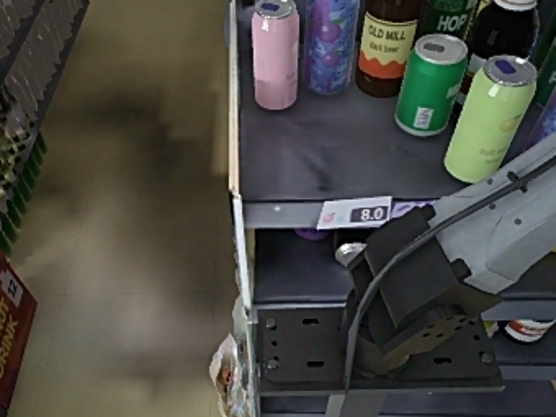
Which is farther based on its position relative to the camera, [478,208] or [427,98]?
[427,98]

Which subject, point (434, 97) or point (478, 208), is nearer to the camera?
point (478, 208)

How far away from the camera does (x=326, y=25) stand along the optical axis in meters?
0.631

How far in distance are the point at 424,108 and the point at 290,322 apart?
1.042 feet

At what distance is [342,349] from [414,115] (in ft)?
1.055

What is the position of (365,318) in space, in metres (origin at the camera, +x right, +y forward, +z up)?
(0.068, 0.417, -0.086)

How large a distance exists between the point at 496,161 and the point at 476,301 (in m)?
0.270

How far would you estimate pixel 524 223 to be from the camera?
0.328 metres

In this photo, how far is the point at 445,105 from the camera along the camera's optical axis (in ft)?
2.056

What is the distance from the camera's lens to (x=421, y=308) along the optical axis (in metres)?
0.356

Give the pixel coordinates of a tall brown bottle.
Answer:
[390,20]

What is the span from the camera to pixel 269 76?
2.136ft

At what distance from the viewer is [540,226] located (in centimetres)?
32.7

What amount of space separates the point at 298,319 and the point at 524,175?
0.789 ft

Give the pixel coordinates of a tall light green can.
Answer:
(489, 89)

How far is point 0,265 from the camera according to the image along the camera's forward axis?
1657 millimetres

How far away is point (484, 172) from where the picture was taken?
59.9 cm

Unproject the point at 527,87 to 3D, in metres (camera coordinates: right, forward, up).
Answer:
(0.239, 0.514, 0.119)
